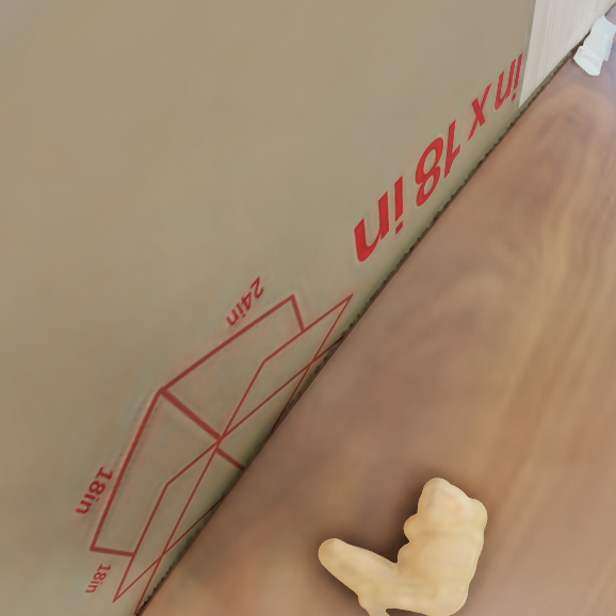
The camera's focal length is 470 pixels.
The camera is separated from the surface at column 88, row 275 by 8.0 centimeters.
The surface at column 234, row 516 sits 16.4 centimeters from the camera.
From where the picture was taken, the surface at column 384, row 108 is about 13.3 centimeters away.
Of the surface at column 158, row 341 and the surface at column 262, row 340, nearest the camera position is the surface at column 158, row 341.
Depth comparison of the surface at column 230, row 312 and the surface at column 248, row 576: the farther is the surface at column 248, row 576.
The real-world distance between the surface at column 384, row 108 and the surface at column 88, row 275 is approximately 9.8 centimeters.
